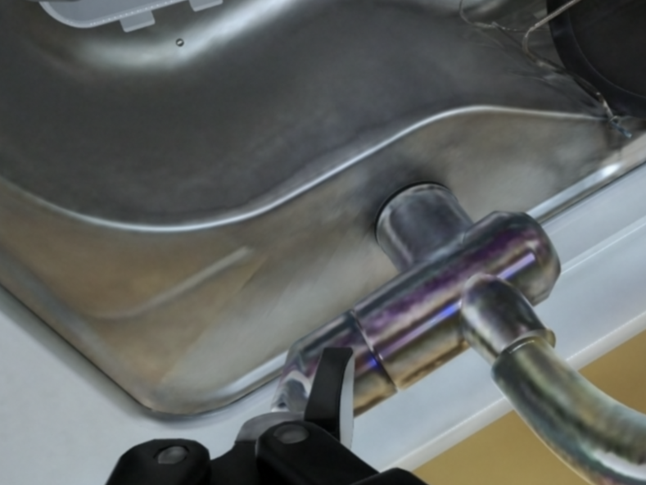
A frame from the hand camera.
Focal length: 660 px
What is the Euclidean distance between the small wire rack at 553,68 and the silver faucet at 447,287? Answer in a sentence.
Taking depth into account, the small wire rack at 553,68 and the silver faucet at 447,287 are 18.2 cm apart.
Between the silver faucet at 447,287 and the small wire rack at 553,68, what's closest to the camera? Answer in a sentence.
Of the silver faucet at 447,287 and the small wire rack at 553,68, nearest the camera position is the silver faucet.
I'm trying to tell which is farther from the camera, the point at 630,196 or the point at 35,296. Answer in a sentence.
From the camera's viewpoint, the farther of the point at 630,196 and the point at 35,296 is the point at 630,196.
